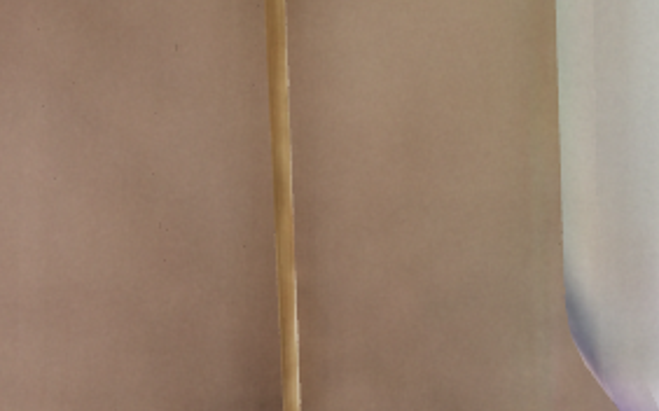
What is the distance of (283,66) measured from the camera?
95 millimetres

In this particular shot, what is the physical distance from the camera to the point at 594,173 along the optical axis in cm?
3.7

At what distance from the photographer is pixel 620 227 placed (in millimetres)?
37

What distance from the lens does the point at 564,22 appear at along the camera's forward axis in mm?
39

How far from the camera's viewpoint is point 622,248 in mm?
37

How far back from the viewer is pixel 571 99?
39 millimetres

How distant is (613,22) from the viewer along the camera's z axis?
3.5cm

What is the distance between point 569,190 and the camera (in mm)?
40

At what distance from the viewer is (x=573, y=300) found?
0.041m

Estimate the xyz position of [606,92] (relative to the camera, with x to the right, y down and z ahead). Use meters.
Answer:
(0.014, -0.006, 0.036)
